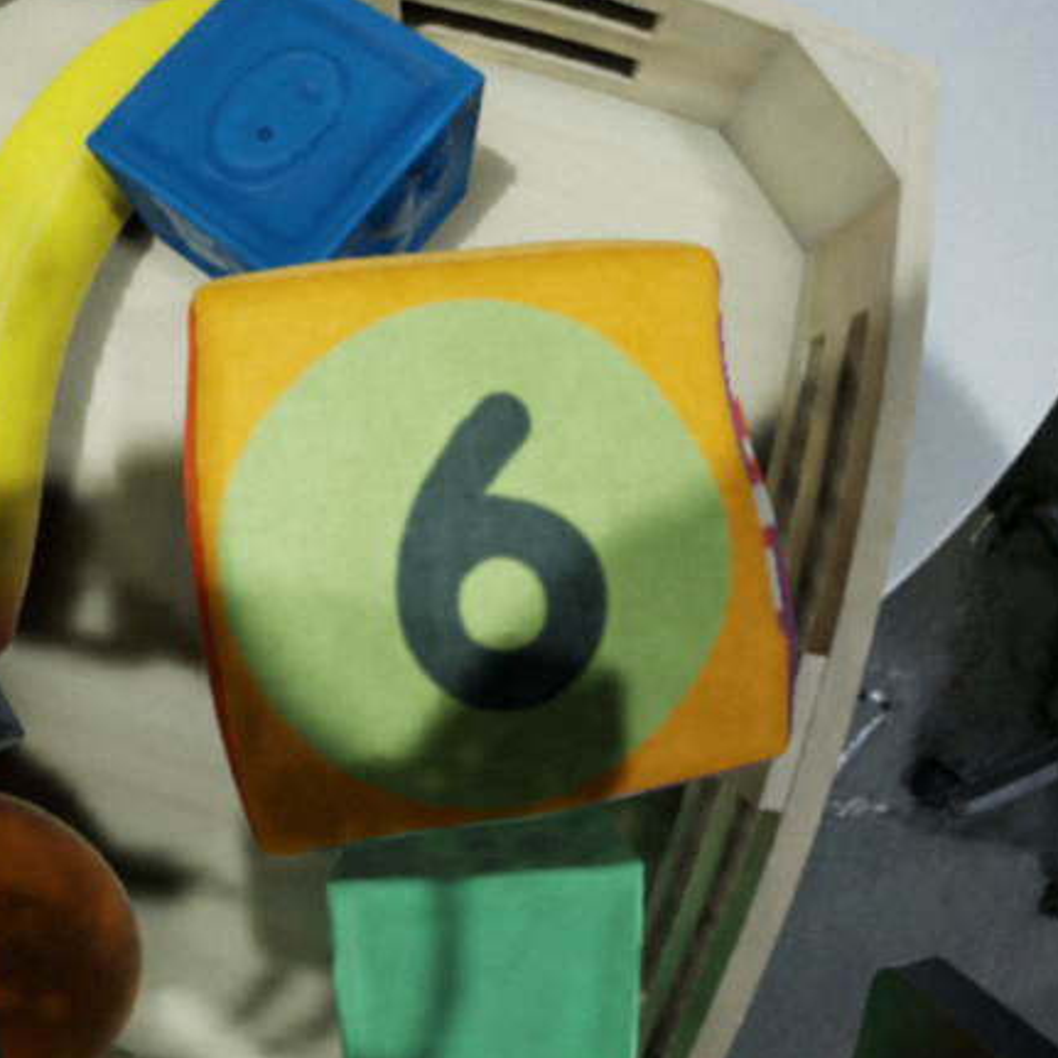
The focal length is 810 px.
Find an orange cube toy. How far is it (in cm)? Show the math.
Pixel: (541, 632)
Opposite edges: (194, 576), (765, 488)
Span in pixels = √((765 − 194)² + (576 − 488)²) = 578 px
True span ≈ 7.8 cm
Depth = focal length × true span ÷ span in pixels = 810 × 7.8 ÷ 578 = 10.9 cm
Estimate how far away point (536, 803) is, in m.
0.10
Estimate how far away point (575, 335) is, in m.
0.11
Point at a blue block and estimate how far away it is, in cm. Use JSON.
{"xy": [281, 175], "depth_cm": 13.7}
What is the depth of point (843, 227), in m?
0.17
